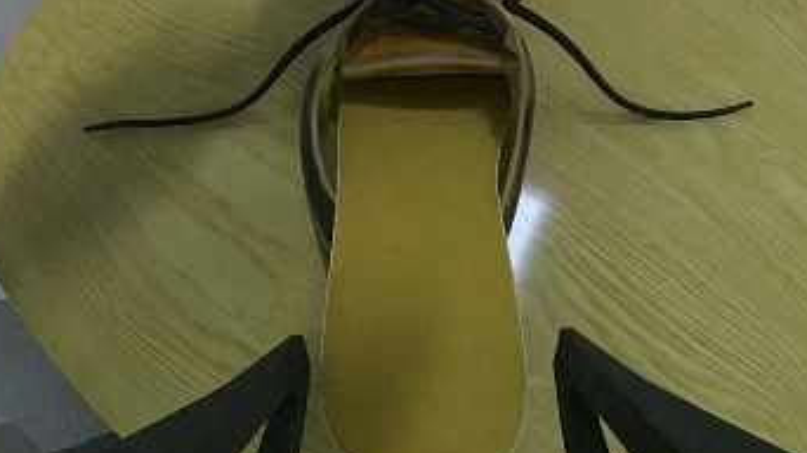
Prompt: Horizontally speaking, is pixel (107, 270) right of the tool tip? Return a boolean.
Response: false

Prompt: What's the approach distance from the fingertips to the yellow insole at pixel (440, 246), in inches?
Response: around 1.1 in

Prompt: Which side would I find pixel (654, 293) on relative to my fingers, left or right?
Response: right

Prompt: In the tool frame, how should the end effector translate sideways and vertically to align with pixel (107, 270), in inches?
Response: left: 7.8 in / down: 1.9 in

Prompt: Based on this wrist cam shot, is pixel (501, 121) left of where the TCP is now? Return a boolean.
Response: false

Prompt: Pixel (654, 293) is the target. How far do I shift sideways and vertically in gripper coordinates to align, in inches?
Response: right: 4.8 in / down: 2.0 in

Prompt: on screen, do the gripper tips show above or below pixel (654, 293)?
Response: below

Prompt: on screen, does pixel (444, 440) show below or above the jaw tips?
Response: below

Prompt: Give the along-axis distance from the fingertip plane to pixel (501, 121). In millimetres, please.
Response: around 89 mm

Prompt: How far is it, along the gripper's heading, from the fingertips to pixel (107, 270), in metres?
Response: around 0.098 m

